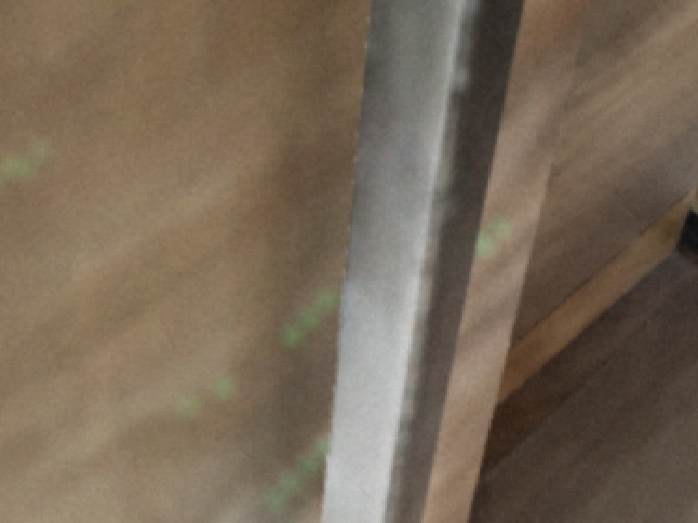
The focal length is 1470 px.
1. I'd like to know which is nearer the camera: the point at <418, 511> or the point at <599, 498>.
point at <418, 511>
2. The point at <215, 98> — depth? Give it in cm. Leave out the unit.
16.0
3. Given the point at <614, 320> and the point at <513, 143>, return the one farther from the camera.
point at <614, 320>
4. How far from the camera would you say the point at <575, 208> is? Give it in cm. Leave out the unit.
87.2
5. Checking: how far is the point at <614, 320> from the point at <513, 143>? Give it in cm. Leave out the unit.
82.4
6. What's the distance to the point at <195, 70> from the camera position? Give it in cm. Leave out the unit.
15.4
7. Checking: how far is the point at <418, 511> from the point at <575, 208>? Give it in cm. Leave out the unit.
70.5
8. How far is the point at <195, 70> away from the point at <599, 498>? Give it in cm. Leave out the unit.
79.6
